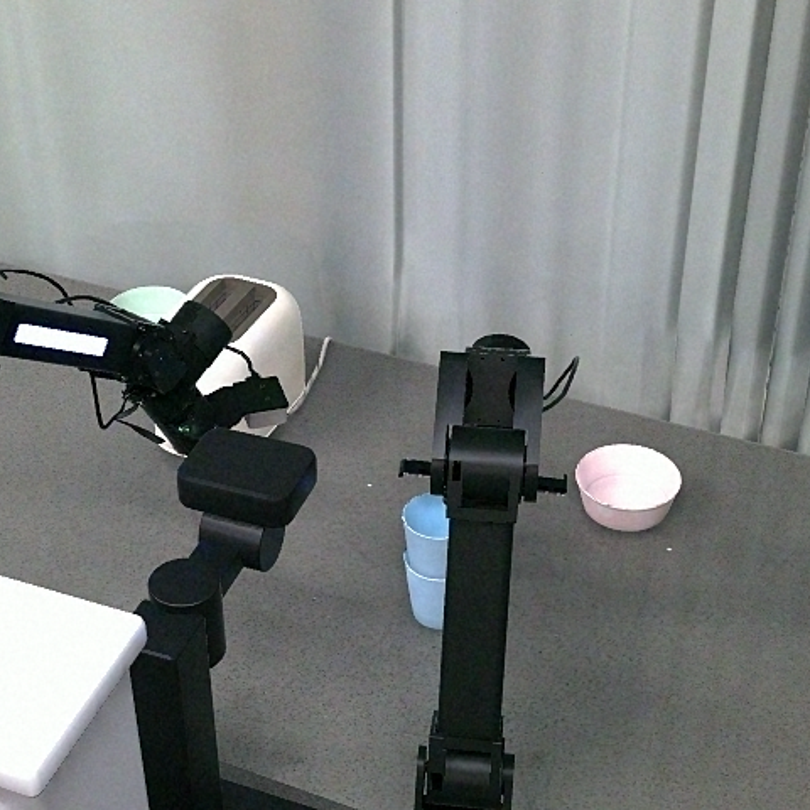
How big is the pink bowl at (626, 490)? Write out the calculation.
Actual size ~ 11.8 cm
Edges: (579, 487), (680, 487)
Apparent size = 680 - 579 = 101 px
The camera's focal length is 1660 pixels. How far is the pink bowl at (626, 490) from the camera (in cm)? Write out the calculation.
Depth = focal length * actual size / apparent size = 1660 * 11.8 / 101 = 193.9 cm
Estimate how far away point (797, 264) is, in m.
1.940
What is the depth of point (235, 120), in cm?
220.4
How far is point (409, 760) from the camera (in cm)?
169.2
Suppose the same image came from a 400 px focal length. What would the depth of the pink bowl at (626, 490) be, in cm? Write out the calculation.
Depth = focal length * actual size / apparent size = 400 * 11.8 / 101 = 46.7 cm
